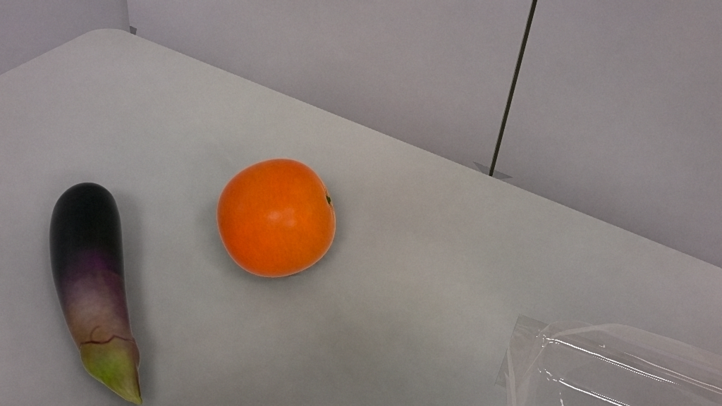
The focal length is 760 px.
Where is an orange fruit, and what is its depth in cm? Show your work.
Pixel: (261, 224)
Edge pixels: (257, 162), (294, 273)
Apparent size = √((294 − 257)² + (273 − 162)²) = 117 px
Real size ≈ 7.5 cm
Distance from the camera = focal length × real size ÷ apparent size = 760 × 7.5 ÷ 117 = 48.7 cm
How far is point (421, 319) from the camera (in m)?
0.496
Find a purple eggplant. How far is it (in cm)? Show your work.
Pixel: (87, 280)
Edge pixels: (58, 301), (126, 291)
Apparent size = √((126 − 58)² + (301 − 291)²) = 69 px
Real size ≈ 3.9 cm
Distance from the camera = focal length × real size ÷ apparent size = 760 × 3.9 ÷ 69 = 43.0 cm
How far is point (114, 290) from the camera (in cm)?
45.1
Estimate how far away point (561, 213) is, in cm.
59.1
